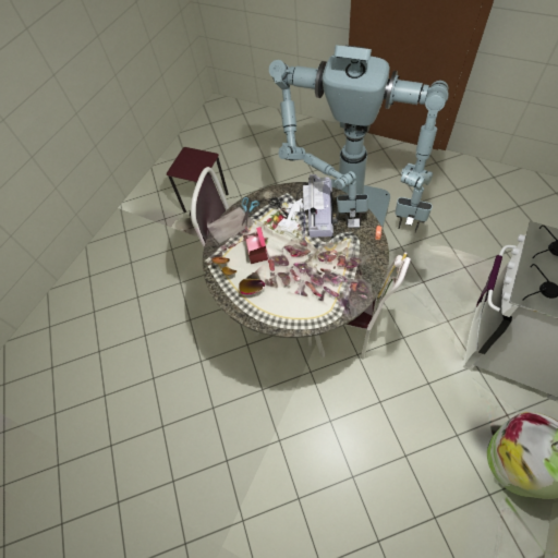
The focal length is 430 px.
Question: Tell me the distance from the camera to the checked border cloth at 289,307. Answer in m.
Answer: 2.13 m

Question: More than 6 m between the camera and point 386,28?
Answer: no

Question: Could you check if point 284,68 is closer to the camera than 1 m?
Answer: no

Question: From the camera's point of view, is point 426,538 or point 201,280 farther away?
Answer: point 201,280

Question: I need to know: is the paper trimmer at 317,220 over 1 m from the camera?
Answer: yes

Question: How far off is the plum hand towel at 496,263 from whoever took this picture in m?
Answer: 2.22 m

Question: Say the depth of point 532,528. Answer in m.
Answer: 2.23 m

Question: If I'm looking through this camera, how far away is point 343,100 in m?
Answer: 2.05 m

